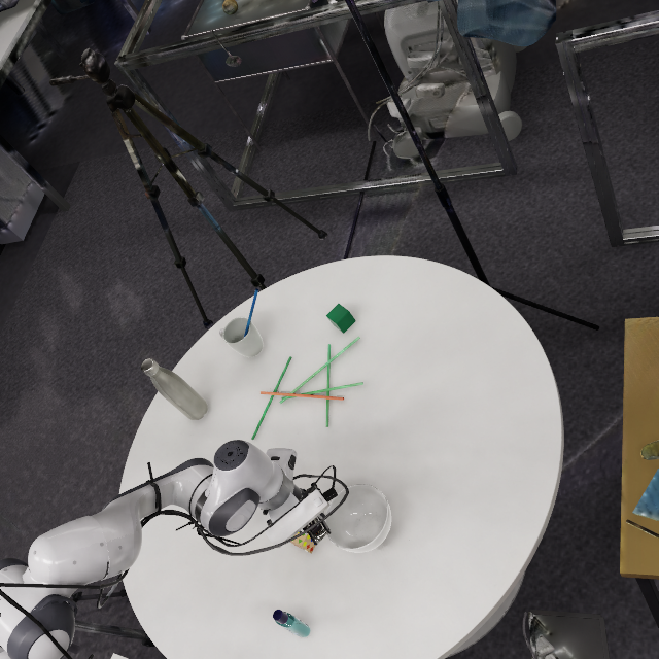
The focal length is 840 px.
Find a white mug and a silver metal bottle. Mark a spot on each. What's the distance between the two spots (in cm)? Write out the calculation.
White mug: pixel (237, 335), depth ≈ 237.2 cm
Silver metal bottle: pixel (187, 395), depth ≈ 224.4 cm
Difference in the image plane ≈ 20.0 cm
Depth difference = 237.2 - 224.4 = 12.8 cm
Straight-line distance = sqrt(difference in the image plane^2 + depth difference^2) = sqrt(20.0^2 + 12.8^2) = 23.7 cm
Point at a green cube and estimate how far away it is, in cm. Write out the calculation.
Location: (339, 311)
Edge pixels: (332, 309), (350, 327)
Apparent size = sqrt((350 - 332)^2 + (327 - 309)^2) = 25 px
Actual size ≈ 6.7 cm
Distance from the camera = focal length * actual size / apparent size = 840 * 6.7 / 25 = 225.1 cm
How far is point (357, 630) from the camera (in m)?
1.795
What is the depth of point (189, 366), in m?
2.452
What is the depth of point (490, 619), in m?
2.414
